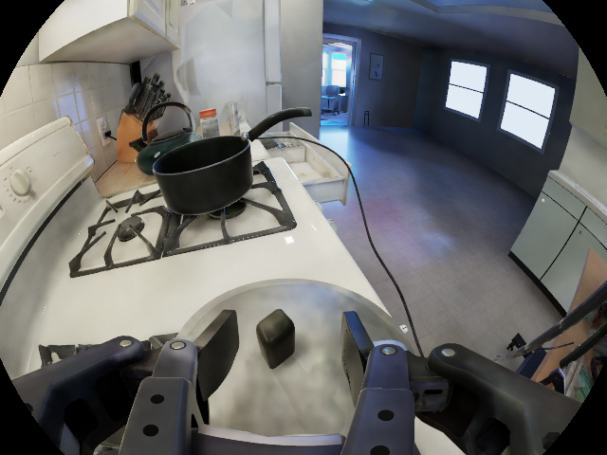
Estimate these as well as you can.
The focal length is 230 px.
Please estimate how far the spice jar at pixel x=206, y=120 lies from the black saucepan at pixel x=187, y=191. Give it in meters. 0.290
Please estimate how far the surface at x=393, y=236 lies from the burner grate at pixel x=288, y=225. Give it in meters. 1.611
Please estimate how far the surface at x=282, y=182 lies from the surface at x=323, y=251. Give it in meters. 0.227
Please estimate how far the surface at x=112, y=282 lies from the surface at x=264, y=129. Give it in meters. 0.387
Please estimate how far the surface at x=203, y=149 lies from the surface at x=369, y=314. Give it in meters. 0.457
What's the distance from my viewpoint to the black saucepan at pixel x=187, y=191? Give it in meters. 0.315
